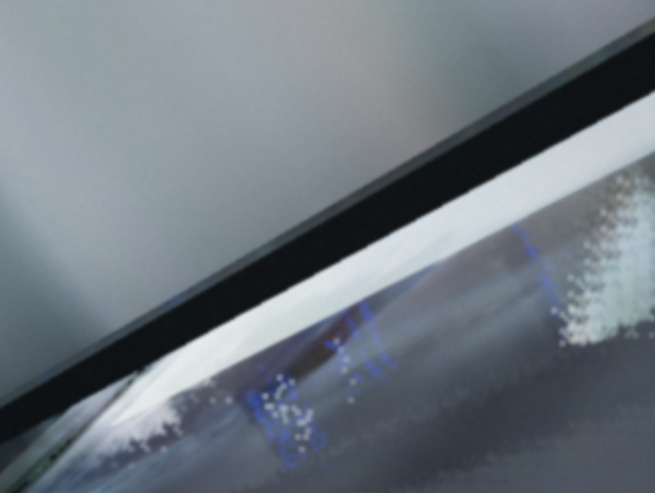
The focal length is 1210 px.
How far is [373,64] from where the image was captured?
813 millimetres

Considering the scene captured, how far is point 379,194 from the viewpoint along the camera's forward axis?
2.627 ft

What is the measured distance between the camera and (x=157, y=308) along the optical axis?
98.8 centimetres

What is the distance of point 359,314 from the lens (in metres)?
1.014

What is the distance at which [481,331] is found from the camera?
30.12 inches

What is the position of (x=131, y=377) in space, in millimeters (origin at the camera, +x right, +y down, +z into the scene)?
(-235, 156, 1450)

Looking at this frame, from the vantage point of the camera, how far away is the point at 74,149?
96.4 centimetres

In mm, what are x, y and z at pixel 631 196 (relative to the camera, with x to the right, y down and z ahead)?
(205, -34, 817)

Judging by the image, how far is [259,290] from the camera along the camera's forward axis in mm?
883

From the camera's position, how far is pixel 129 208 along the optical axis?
0.967 meters

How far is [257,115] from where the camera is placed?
87.3 centimetres
